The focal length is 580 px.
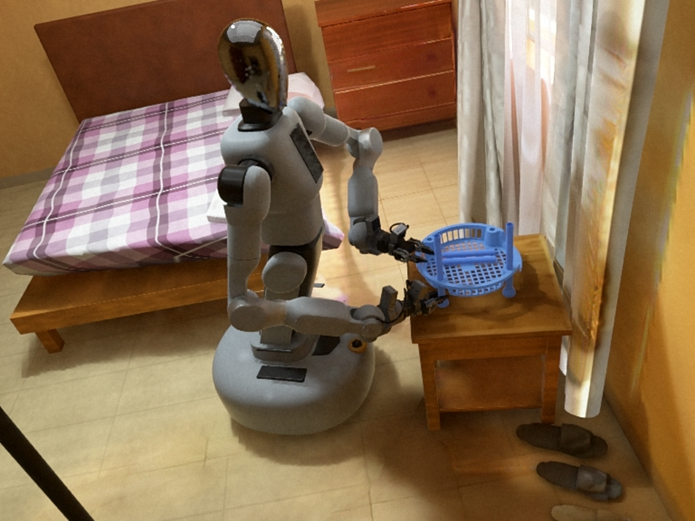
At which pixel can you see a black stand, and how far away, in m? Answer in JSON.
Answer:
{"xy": [36, 473], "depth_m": 0.689}

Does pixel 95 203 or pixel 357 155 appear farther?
pixel 95 203

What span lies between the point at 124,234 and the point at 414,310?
4.312 ft

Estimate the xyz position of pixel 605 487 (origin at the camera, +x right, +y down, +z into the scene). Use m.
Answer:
(0.788, 0.691, 1.767)

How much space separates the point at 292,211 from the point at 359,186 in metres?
0.406

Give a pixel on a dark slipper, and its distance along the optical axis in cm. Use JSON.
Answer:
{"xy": [537, 433], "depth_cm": 193.6}

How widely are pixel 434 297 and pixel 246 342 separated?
776 mm

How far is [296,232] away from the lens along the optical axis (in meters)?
1.720

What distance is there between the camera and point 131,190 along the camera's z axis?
2.697 m

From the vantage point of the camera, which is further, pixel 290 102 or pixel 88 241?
pixel 88 241

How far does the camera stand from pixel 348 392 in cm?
202.2

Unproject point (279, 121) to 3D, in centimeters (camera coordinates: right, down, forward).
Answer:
(-18.7, -38.0, 158.5)

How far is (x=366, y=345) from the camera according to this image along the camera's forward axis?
82.16 inches

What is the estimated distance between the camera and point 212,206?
2.383 metres

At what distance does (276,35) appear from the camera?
145.4cm

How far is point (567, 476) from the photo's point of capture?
5.955 ft

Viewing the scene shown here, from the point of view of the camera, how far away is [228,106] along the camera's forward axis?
317.4cm

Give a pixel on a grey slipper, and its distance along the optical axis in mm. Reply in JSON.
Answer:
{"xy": [574, 478], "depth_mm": 1805}

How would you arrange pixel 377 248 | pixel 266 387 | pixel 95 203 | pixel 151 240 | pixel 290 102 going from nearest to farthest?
pixel 290 102
pixel 377 248
pixel 266 387
pixel 151 240
pixel 95 203

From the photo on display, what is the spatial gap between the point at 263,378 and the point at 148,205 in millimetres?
1012

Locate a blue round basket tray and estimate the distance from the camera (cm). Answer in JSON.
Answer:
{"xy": [488, 232], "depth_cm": 194.1}
